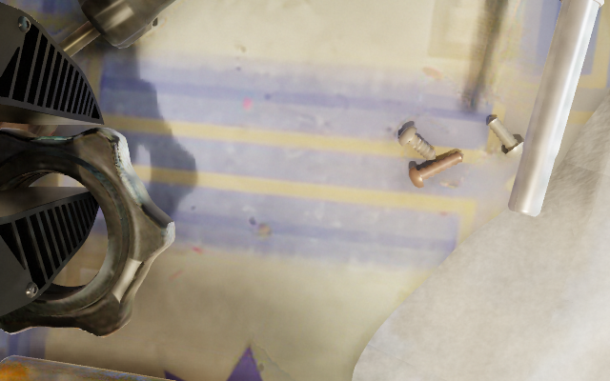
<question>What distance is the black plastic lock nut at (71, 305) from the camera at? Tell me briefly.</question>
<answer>The black plastic lock nut at (71, 305) has a depth from the camera of 17.2 centimeters.</answer>
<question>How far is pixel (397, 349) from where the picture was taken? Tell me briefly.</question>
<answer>The depth of pixel (397, 349) is 20.3 centimeters.</answer>
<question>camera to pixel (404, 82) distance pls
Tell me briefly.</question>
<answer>Pixel (404, 82) lies at roughly 20.5 centimeters from the camera.</answer>
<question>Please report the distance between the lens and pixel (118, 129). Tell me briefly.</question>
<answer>Pixel (118, 129) sits 21.8 centimeters from the camera.</answer>
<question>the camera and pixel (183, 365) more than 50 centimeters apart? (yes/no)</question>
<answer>No</answer>
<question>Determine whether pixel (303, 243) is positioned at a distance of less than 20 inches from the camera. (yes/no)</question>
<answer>Yes</answer>
